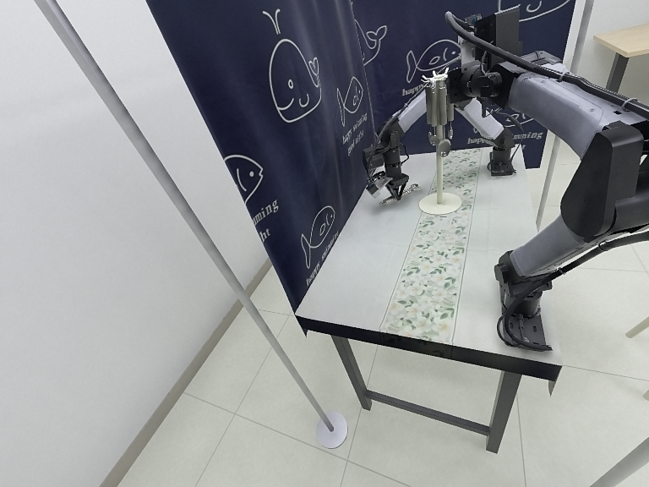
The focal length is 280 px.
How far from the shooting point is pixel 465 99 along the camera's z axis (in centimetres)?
60.5

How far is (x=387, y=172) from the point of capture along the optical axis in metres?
1.009

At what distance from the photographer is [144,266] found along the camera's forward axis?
135.8 centimetres

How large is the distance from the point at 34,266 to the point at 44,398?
49.9cm

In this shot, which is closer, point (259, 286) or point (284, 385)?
point (284, 385)

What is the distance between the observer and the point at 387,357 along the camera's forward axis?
1.403m

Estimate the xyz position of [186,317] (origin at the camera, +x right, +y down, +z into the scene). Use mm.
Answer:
(-779, 417, 1572)

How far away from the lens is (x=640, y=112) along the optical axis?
28.8 centimetres

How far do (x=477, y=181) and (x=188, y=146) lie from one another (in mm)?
1453

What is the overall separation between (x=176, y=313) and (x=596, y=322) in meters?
2.055

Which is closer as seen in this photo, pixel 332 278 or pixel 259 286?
pixel 332 278

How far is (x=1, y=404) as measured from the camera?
0.948m

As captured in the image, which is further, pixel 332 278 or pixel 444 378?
pixel 444 378

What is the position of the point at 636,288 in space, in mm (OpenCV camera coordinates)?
(1495, 216, 1336)

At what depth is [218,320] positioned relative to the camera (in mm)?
1781

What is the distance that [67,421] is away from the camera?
1.110 meters

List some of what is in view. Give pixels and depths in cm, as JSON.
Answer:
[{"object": "white utensil rack", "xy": [438, 202], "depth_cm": 101.2}, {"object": "hanging kitchen utensil", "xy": [433, 101], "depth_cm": 79.5}]

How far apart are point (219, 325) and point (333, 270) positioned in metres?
1.202
